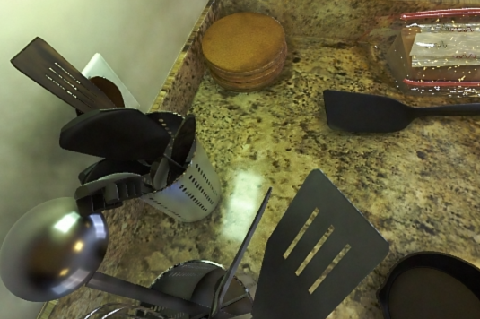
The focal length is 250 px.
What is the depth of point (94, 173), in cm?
24.6
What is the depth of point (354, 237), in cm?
16.2
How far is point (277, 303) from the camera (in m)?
0.182
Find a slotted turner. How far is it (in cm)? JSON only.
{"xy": [283, 303], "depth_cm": 18.1}
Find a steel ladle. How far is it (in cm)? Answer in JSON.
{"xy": [47, 234], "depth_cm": 18.1}
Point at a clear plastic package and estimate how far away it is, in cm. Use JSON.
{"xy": [412, 57], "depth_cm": 44.5}
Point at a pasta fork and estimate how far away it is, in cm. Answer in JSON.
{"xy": [113, 185], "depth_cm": 16.4}
